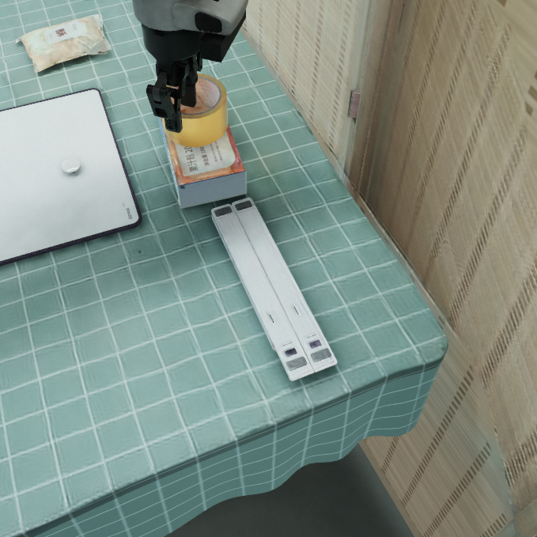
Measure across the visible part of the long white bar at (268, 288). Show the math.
Actual size ≈ 6.2 cm
Endpoints: (249, 299), (292, 276)
Apparent size = √((292 - 249)² + (299 - 276)²) = 49 px
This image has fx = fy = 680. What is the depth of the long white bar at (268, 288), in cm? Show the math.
Distance = focal length × actual size / apparent size = 680 × 6.2 / 49 = 86.0 cm
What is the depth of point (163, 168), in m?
1.010
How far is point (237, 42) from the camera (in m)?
1.187
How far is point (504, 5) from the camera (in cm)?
58.0
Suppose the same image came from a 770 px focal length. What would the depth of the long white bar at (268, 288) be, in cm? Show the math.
Distance = focal length × actual size / apparent size = 770 × 6.2 / 49 = 97.4 cm
